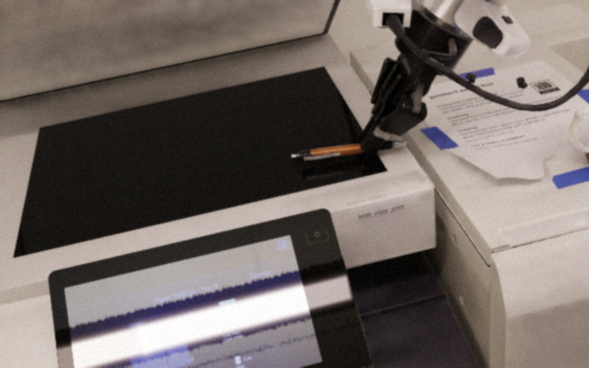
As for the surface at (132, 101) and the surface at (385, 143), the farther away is the surface at (132, 101).
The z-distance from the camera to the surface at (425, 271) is 90.2 centimetres.
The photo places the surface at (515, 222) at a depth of 73.4 centimetres.
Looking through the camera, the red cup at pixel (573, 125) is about 74.0 centimetres away.
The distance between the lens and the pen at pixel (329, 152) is 83.8 centimetres.
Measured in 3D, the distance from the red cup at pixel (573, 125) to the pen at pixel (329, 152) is 27.3 centimetres.
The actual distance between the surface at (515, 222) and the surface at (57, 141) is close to 63.1 centimetres.
